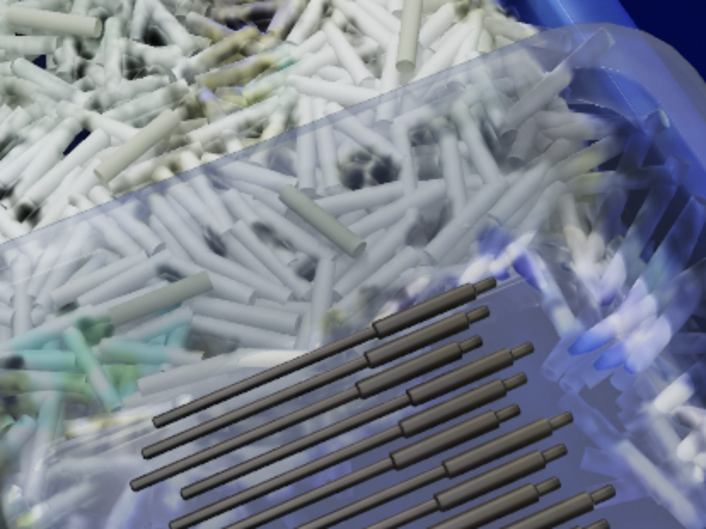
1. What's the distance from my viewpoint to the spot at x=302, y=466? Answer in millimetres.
274 millimetres.
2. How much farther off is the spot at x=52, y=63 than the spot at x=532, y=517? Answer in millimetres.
Estimated 85 millimetres.
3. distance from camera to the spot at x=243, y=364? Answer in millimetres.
293 millimetres.
